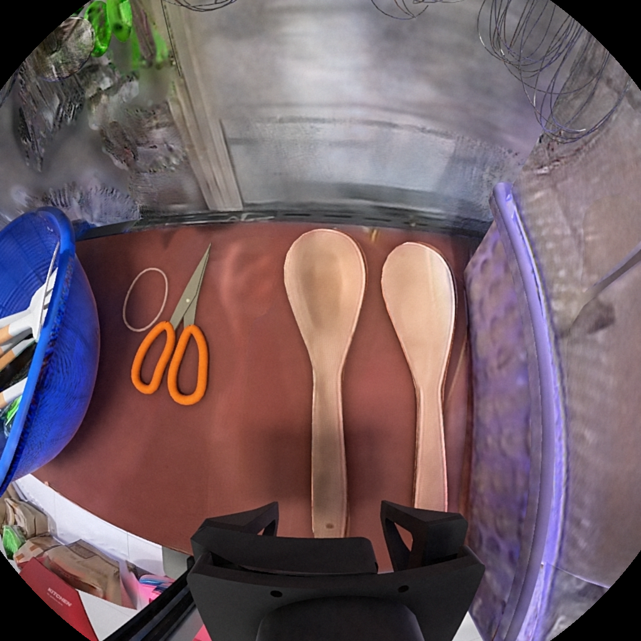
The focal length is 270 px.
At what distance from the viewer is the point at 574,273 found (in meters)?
0.11

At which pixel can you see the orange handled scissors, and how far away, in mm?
[188, 300], 270 mm

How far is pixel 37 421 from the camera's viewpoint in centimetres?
11.8

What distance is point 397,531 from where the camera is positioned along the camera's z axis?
12.7 cm

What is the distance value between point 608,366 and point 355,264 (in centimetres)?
24.7

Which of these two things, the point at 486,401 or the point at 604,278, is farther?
the point at 486,401

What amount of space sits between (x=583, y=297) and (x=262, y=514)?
8.44 inches

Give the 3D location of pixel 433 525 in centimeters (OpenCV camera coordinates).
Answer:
(4.6, 8.4, 8.2)

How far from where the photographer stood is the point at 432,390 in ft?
0.76

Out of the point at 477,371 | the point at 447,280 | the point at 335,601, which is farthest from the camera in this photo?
the point at 447,280

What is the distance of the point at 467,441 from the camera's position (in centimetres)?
21.3

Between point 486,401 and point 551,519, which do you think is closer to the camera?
point 551,519

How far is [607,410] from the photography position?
0.244 feet

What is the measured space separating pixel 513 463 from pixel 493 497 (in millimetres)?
36

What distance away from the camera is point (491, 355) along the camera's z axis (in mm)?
197

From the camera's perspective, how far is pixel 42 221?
0.615 feet

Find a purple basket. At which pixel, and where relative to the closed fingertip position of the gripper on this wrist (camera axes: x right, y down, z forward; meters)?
(507,507), offset (0.117, -0.003, -0.031)

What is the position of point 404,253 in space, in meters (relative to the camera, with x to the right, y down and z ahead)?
(0.094, -0.075, 0.289)

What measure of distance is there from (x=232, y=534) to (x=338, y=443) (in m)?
0.14

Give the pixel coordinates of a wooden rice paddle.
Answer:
(328, 297)
